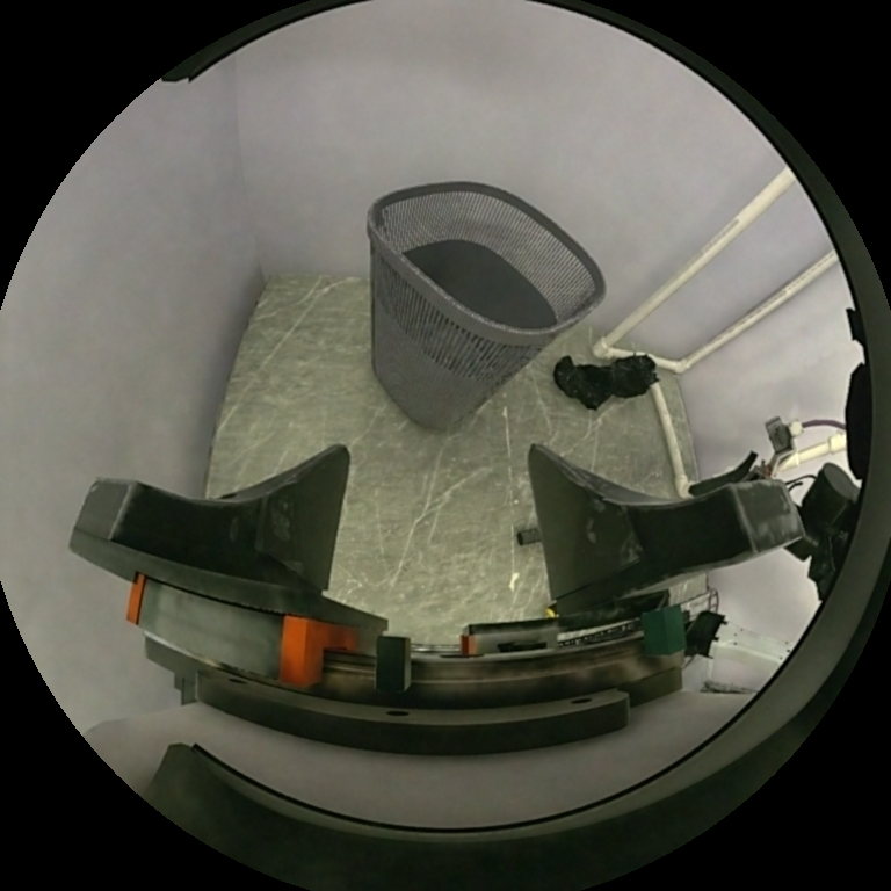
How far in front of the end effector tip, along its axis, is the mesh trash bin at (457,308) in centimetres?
14.6 cm
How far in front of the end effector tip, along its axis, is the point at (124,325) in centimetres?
14.7 cm
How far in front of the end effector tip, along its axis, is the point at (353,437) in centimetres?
20.6 cm
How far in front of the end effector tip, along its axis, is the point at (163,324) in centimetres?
21.1 cm
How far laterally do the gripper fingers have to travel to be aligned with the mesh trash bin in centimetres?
Right: 1.5 cm
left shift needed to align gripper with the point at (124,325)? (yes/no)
Yes
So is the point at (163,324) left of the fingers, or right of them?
Left
